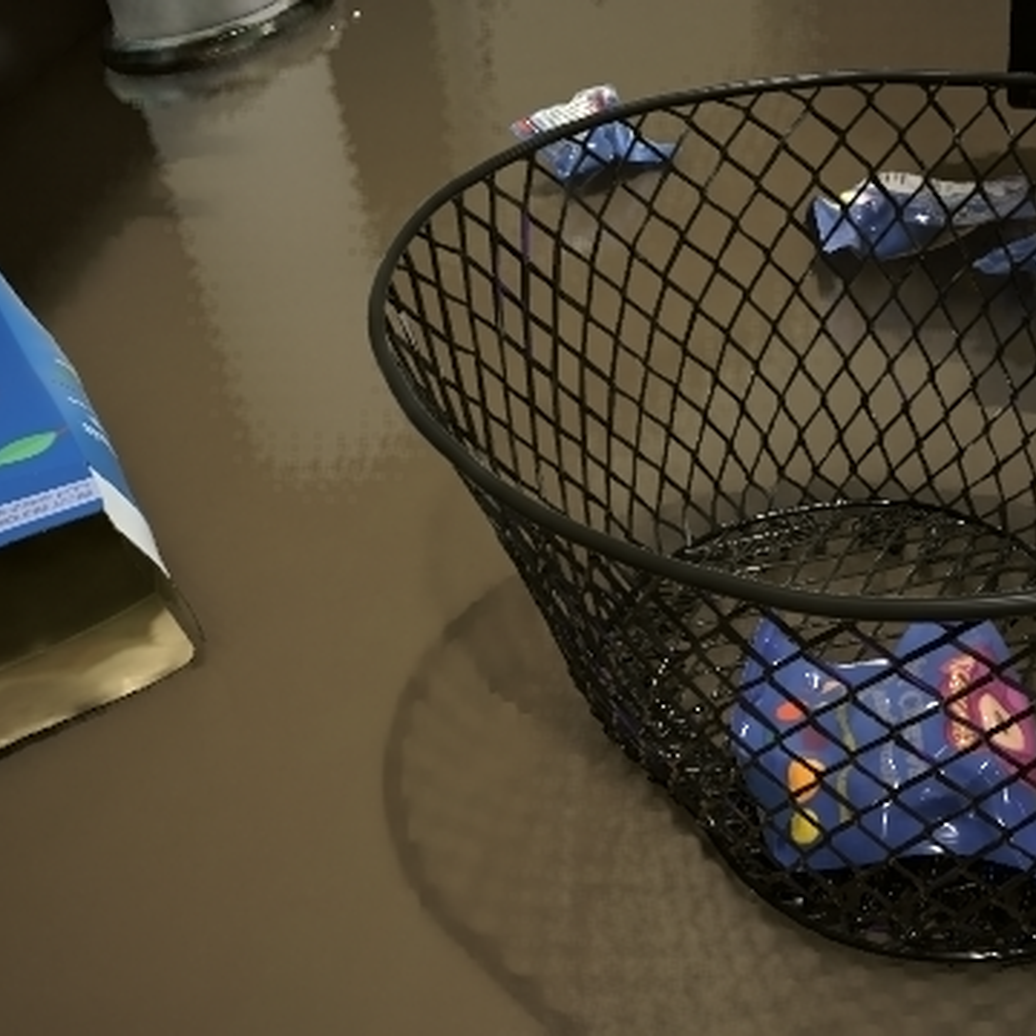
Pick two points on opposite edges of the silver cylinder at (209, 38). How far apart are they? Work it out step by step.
Real size ≈ 13.6 cm
Edges: (98, 52), (307, 27)
Size in the image = sqrt((307 - 98)^2 + (52 - 27)^2) = 210 px
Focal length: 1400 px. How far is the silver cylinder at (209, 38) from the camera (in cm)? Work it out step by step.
Depth = focal length * real size / size in the image = 1400 * 13.6 / 210 = 90.7 cm
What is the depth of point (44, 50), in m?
0.955
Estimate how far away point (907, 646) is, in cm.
28.9
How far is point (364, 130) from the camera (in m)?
0.702
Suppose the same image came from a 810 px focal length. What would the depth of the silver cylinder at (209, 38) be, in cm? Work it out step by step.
Depth = focal length * real size / size in the image = 810 * 13.6 / 210 = 52.5 cm
